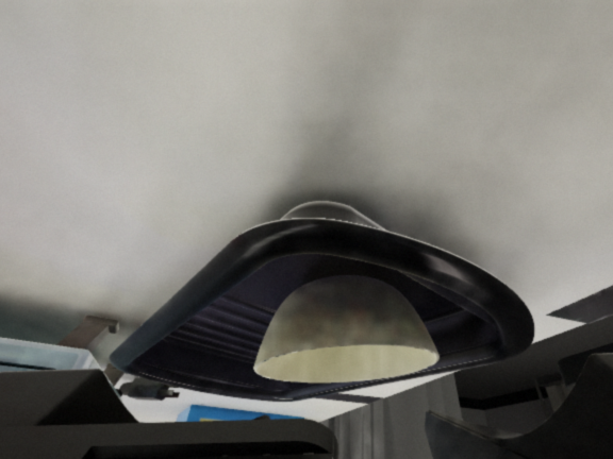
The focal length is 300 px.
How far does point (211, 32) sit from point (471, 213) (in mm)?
100

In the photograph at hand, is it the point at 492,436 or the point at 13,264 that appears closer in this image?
the point at 492,436

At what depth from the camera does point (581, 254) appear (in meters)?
0.12

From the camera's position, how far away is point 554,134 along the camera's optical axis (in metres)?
0.08

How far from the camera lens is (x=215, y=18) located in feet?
0.23

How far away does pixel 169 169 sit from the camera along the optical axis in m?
0.11

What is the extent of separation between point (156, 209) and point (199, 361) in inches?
6.77

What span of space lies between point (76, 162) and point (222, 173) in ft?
0.16

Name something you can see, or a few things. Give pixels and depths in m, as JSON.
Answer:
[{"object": "cream bowl", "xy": [360, 323], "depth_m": 0.106}]

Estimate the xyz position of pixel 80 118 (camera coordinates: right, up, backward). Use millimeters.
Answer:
(-66, 33, -98)

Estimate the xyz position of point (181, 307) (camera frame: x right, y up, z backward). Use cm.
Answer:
(-4.9, -3.2, -12.9)

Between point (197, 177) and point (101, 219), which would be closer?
point (197, 177)

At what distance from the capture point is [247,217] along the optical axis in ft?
0.41

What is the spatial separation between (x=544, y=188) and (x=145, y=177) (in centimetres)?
14.0

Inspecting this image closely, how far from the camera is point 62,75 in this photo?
88 millimetres

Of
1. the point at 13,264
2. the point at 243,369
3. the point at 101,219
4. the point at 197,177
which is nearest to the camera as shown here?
the point at 197,177

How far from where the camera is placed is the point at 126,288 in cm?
18.9

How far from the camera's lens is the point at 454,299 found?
0.12m
